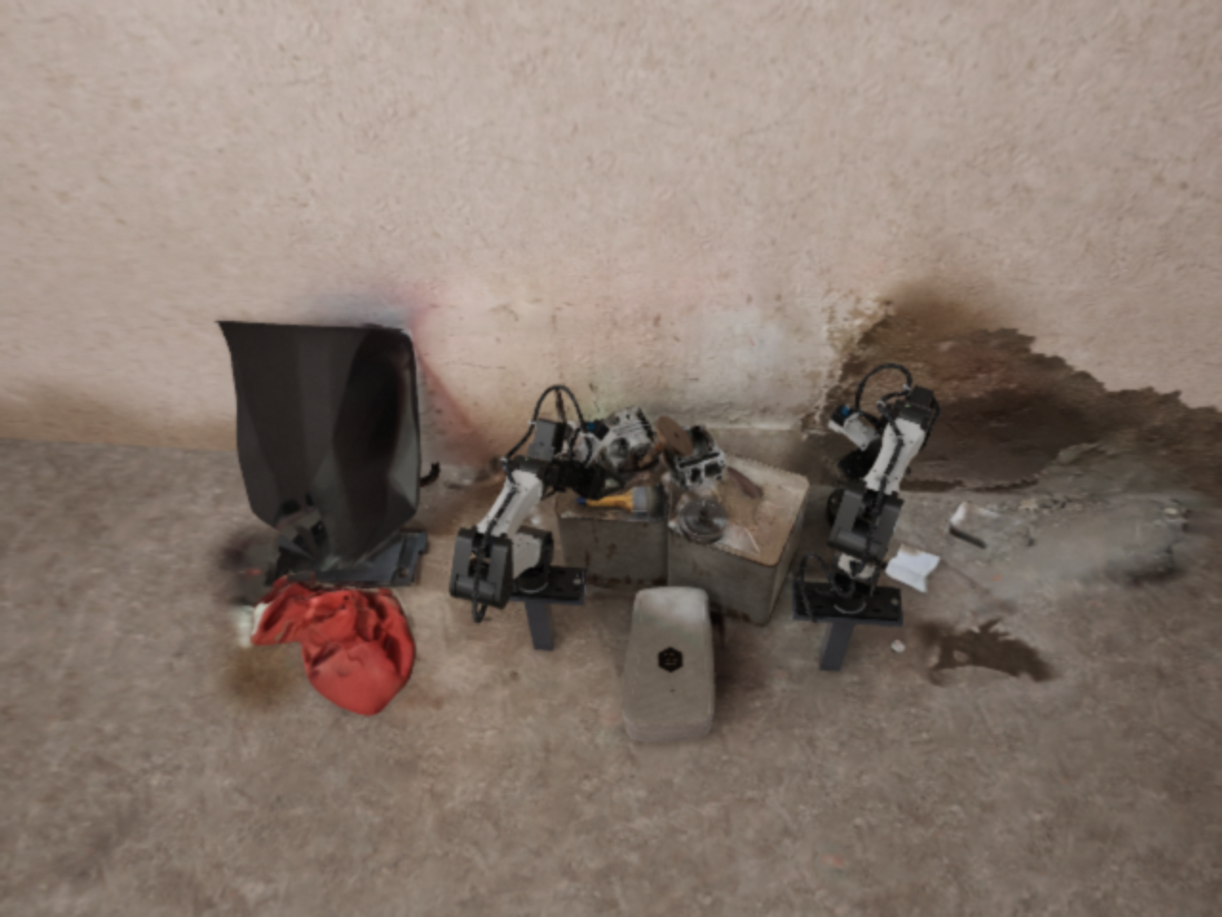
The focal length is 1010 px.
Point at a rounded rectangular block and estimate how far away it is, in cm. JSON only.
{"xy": [663, 686], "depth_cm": 204.6}
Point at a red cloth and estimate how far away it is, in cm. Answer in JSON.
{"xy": [363, 669], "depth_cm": 214.5}
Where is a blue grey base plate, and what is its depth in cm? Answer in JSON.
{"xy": [400, 547], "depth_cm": 237.9}
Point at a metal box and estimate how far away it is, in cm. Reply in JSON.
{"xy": [770, 543], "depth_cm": 206.2}
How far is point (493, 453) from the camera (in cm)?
249.1
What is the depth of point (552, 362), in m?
2.207
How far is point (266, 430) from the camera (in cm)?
227.6
